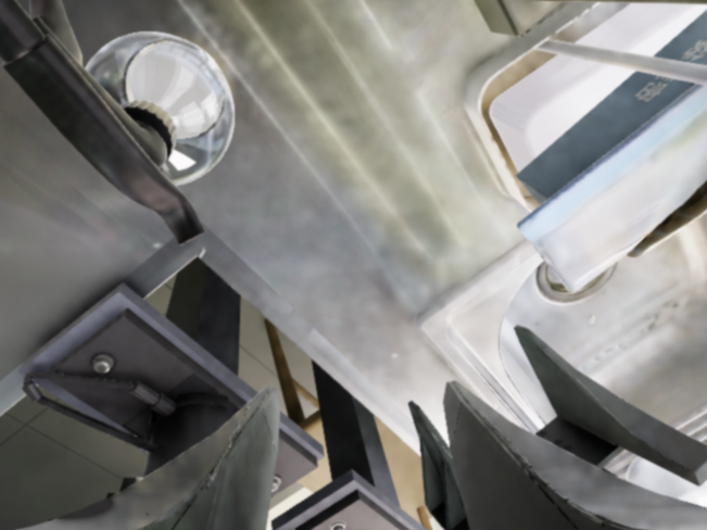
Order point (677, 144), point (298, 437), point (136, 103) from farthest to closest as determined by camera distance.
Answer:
point (298, 437), point (677, 144), point (136, 103)

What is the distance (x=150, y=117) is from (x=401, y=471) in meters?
0.95

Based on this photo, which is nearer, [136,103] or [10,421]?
[136,103]

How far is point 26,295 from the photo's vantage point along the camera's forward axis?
333 mm

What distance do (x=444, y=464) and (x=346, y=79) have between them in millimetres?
240

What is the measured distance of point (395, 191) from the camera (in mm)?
344

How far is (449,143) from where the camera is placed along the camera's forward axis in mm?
333

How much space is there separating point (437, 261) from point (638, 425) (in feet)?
0.54

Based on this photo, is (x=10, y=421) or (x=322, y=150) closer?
(x=322, y=150)

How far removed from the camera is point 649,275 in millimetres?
670

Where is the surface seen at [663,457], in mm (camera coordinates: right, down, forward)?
(170, 106, 280)

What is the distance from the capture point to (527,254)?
382 millimetres

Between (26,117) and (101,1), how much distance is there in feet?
0.27

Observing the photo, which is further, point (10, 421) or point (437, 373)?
point (10, 421)

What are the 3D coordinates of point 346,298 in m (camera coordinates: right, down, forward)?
(-0.005, 0.025, 0.380)

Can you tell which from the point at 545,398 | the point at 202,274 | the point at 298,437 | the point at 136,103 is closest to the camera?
the point at 136,103

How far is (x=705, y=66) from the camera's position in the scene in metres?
0.19

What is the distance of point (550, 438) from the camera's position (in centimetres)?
34.6

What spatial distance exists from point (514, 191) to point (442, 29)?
0.12 meters

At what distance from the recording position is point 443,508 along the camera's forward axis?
0.32 metres

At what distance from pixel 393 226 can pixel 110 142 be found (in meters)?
0.23

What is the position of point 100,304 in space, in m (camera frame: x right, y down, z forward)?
(-0.169, 0.026, 0.325)

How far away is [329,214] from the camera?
1.126 feet
